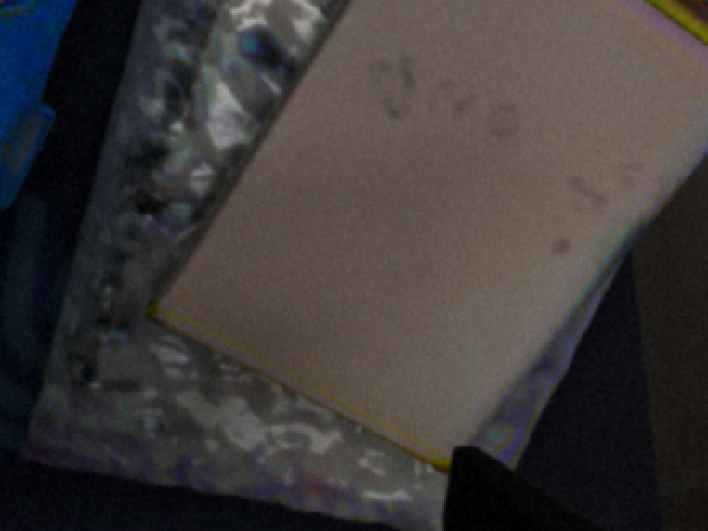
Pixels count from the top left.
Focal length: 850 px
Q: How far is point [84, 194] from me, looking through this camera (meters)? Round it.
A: 0.14 m
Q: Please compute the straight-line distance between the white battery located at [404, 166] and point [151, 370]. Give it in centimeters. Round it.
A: 6 cm
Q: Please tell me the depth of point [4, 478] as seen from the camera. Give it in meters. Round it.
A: 0.16 m
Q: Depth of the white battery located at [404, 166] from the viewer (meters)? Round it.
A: 0.14 m
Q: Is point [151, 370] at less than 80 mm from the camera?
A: no
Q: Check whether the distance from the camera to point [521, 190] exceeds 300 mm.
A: no
